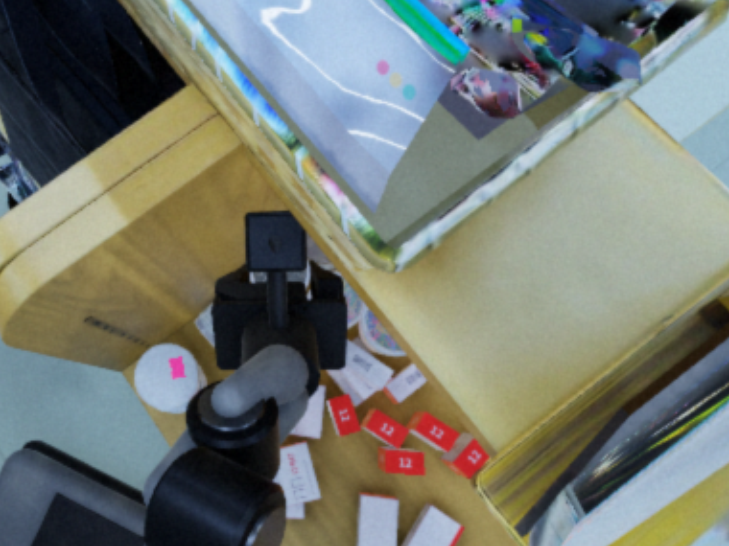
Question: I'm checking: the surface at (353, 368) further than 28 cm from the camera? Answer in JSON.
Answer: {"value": true}

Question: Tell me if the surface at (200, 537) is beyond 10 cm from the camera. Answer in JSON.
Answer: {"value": true}

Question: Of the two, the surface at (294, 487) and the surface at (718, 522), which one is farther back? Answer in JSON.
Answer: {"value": "surface at (294, 487)"}

